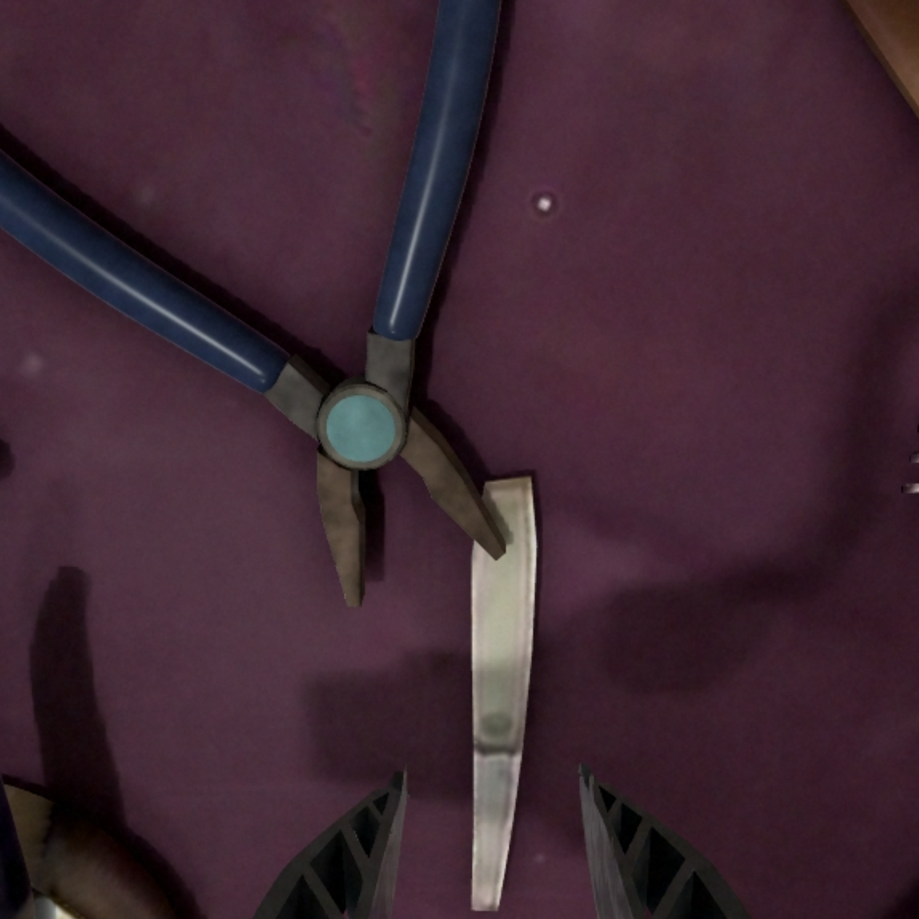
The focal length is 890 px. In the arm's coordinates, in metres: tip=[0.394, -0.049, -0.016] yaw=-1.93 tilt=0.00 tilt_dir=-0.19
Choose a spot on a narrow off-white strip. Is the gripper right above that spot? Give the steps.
Narrow off-white strip: pixel (501, 698)
Going straight down, the gripper lands at: (491, 703)
Gap right in the image ≈ 0.003 m
Gap up in the image ≈ 0.001 m
Image right, in the arm's axes = (cos(yaw), sin(yaw)) = (cos(-1.93), sin(-1.93)) = (-0.352, -0.936)
Image up, in the arm's axes = (-sin(yaw), cos(yaw)) = (0.936, -0.352)
Move = gap right × image right + gap up × image up = 0.003 × (-0.352, -0.936) + 0.001 × (0.936, -0.352) = (0.000, -0.003) m
Target = tip + move = (0.394, -0.049) + (0.000, -0.003) = (0.394, -0.052) m
Distance to move = √(0.000² + (-0.003)²) = 0.003 m
Lined up (within 0.02 m)? 0.003 < 0.02, so yes
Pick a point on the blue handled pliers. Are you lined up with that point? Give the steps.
Blue handled pliers: pixel (204, 330)
Going straight down, the gripper lands at: (491, 703)
Gap right in the image ≈ -0.051 m
Gap up in the image ≈ 0.082 m
Image right, in the arm's axes = (cos(yaw), sin(yaw)) = (cos(-1.93), sin(-1.93)) = (-0.352, -0.936)
Image up, in the arm's axes = (-sin(yaw), cos(yaw)) = (0.936, -0.352)
Move = gap right × image right + gap up × image up = -0.051 × (-0.352, -0.936) + 0.082 × (0.936, -0.352) = (0.095, 0.019) m
Target = tip + move = (0.394, -0.049) + (0.095, 0.019) = (0.489, -0.030) m
Distance to move = √(0.095² + 0.019²) = 0.097 m
Lined up (within 0.02 m)? 0.097 ≥ 0.02, so no
